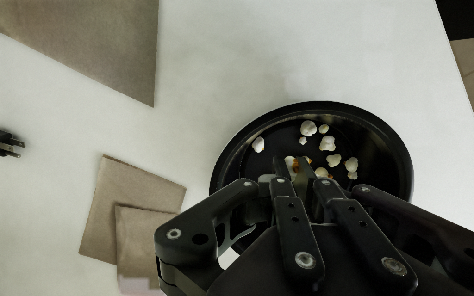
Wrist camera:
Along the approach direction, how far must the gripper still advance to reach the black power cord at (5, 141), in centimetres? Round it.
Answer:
7 cm.
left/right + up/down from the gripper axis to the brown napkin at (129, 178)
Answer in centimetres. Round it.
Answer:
17 cm left / 5 cm down.
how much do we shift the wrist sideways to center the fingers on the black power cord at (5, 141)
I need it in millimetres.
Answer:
295 mm left.
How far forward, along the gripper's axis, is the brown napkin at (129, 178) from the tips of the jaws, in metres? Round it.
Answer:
0.08 m.
